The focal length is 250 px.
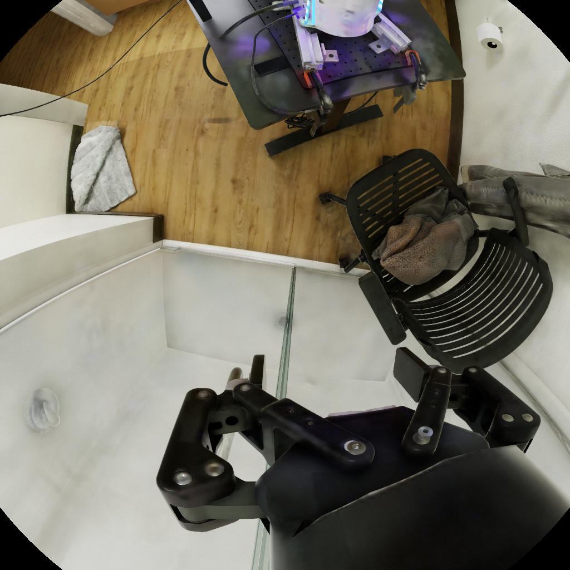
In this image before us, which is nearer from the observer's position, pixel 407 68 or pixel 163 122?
pixel 407 68

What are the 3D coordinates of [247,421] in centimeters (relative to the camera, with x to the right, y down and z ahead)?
(-1.7, 6.2, 10.1)

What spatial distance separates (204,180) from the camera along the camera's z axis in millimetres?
1198

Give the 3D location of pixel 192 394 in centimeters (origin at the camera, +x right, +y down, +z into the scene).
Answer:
(-4.0, 4.8, 9.6)

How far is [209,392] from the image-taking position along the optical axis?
99 millimetres

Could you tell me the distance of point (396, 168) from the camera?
694mm

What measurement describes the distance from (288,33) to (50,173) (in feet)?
5.221

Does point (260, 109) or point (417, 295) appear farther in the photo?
point (417, 295)

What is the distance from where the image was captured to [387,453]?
6.2 cm

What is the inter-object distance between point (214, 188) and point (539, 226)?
4.562 ft

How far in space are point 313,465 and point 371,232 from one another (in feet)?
2.615

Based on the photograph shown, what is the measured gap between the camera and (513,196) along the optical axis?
454 millimetres

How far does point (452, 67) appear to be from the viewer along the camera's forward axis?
1.160 ft

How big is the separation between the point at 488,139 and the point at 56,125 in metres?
2.343

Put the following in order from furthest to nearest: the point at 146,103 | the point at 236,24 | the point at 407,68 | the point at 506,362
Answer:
the point at 146,103 > the point at 506,362 > the point at 407,68 > the point at 236,24

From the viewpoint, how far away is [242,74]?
1.349 ft

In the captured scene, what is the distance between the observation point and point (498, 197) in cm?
53.3
